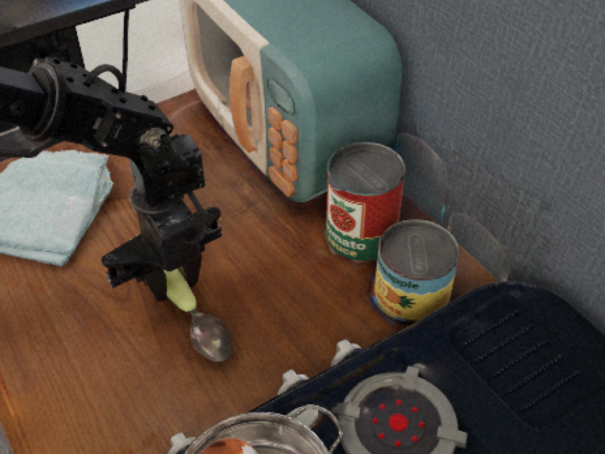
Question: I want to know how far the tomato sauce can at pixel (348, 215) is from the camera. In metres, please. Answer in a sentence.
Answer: The picture puts the tomato sauce can at pixel (348, 215) at a depth of 0.654 m.

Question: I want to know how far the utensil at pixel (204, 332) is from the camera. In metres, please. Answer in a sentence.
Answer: The picture puts the utensil at pixel (204, 332) at a depth of 0.615 m.

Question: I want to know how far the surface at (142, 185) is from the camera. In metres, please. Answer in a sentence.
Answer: The picture puts the surface at (142, 185) at a depth of 0.559 m.

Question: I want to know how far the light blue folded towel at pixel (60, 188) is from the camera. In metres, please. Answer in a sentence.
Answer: The picture puts the light blue folded towel at pixel (60, 188) at a depth of 0.732 m.

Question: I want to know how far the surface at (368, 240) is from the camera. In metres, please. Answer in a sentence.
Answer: The picture puts the surface at (368, 240) at a depth of 0.672 m.

